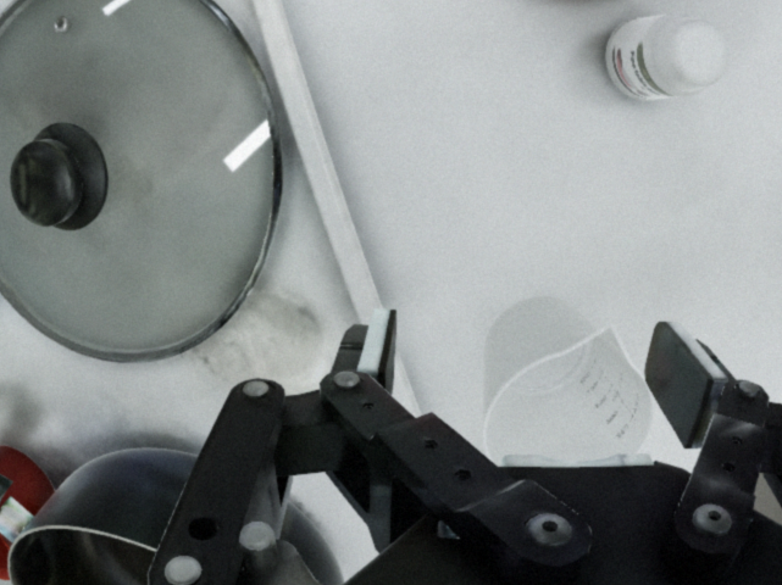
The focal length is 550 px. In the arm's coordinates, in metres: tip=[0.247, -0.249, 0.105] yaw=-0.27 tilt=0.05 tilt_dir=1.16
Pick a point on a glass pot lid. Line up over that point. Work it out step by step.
Glass pot lid: pixel (81, 124)
Going straight down, the gripper lands at: (483, 226)
Offset right in the image: about -0.218 m
Offset up in the image: about 0.054 m
Image right, in the arm's axes = (cos(yaw), sin(yaw)) = (cos(-0.27), sin(-0.27)) = (0.964, -0.267)
Image up, in the arm's axes = (-sin(yaw), cos(yaw)) = (0.267, 0.964)
Move = offset right * image right + offset up * image up = -0.218 * (0.964, -0.267) + 0.054 * (0.267, 0.964) = (-0.196, 0.110) m
New position = tip + move = (0.247, -0.249) + (-0.196, 0.110) = (0.051, -0.139) m
Length of the move = sqrt((-0.196)^2 + 0.110^2) = 0.225 m
Lined up before the move (within 0.02 m)? 0.225 >= 0.02, so no
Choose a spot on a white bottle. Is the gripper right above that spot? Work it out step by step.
White bottle: pixel (648, 70)
Going straight down, the gripper lands at: (483, 226)
Offset right in the image: about 0.064 m
Offset up in the image: about 0.089 m
Image right, in the arm's axes = (cos(yaw), sin(yaw)) = (cos(-0.27), sin(-0.27)) = (0.964, -0.267)
Image up, in the arm's axes = (-sin(yaw), cos(yaw)) = (0.267, 0.964)
Move = offset right * image right + offset up * image up = 0.064 * (0.964, -0.267) + 0.089 * (0.267, 0.964) = (0.085, 0.069) m
New position = tip + move = (0.247, -0.249) + (0.085, 0.069) = (0.332, -0.180) m
Length of the move = sqrt(0.085^2 + 0.069^2) = 0.109 m
Lined up (within 0.02 m)? 0.109 >= 0.02, so no
